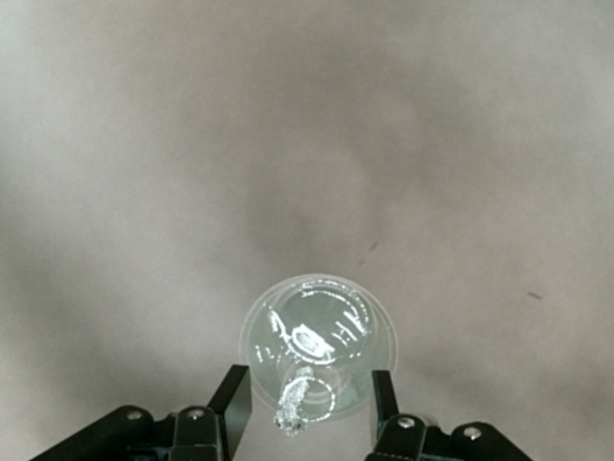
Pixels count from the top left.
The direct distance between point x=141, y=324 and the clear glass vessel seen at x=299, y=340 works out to 13.1 cm.
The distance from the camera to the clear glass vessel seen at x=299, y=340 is 17.5 cm.
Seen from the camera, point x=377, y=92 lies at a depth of 22.4 cm.
